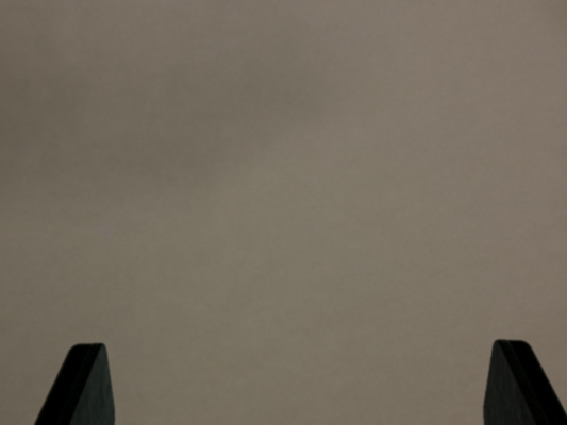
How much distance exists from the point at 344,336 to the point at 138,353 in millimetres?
88

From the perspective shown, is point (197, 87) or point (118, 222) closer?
point (197, 87)

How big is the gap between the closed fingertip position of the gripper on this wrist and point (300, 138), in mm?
100

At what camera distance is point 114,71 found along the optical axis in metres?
0.221

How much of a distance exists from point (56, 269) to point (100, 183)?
47 millimetres

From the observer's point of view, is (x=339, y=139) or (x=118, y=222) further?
(x=118, y=222)

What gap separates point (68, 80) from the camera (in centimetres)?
22.4

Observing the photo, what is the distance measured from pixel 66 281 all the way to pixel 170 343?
0.050 m

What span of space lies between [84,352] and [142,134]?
11.7cm

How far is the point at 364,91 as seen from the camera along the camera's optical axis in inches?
8.70

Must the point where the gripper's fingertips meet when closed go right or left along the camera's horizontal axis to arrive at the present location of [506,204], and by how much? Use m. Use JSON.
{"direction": "right", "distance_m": 0.076}

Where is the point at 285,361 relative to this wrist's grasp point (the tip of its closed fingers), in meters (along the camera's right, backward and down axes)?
(-0.002, -0.145, 0.034)

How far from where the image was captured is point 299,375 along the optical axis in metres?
0.297

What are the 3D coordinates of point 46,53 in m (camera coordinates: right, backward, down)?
(-0.075, -0.219, -0.050)

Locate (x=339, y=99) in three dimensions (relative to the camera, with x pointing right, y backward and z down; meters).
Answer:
(0.018, -0.223, -0.037)

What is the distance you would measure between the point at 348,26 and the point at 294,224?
0.076 m

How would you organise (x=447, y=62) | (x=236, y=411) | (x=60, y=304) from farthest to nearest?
(x=236, y=411) → (x=60, y=304) → (x=447, y=62)

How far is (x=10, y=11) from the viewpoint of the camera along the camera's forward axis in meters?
0.212

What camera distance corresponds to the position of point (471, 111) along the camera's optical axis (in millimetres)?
223

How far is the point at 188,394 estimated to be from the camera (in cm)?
30.7

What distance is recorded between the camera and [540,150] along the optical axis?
230 mm

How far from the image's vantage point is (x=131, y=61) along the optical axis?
0.219 m

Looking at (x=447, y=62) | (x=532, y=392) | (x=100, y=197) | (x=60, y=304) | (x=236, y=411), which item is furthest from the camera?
(x=236, y=411)

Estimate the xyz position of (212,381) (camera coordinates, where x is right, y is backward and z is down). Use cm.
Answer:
(-3.1, -30.1, 7.4)

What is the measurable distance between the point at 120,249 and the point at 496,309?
0.484 feet

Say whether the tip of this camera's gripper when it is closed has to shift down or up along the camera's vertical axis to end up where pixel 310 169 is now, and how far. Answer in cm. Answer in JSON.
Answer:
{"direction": "up", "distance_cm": 4.4}
